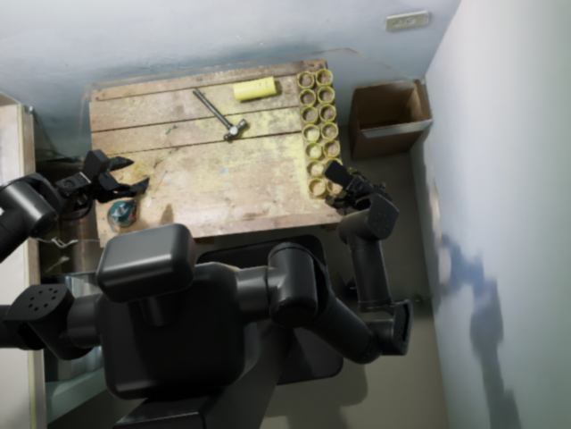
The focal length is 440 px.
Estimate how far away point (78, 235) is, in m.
2.364
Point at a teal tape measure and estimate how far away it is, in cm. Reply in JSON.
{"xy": [124, 207], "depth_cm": 138.3}
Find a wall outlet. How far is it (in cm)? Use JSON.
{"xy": [401, 21], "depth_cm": 136.0}
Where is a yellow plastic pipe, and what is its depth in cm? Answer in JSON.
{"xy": [244, 90], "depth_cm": 136.1}
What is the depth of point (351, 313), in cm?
88.5
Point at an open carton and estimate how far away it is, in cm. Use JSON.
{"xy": [392, 104], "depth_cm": 201.4}
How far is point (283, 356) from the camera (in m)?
1.625
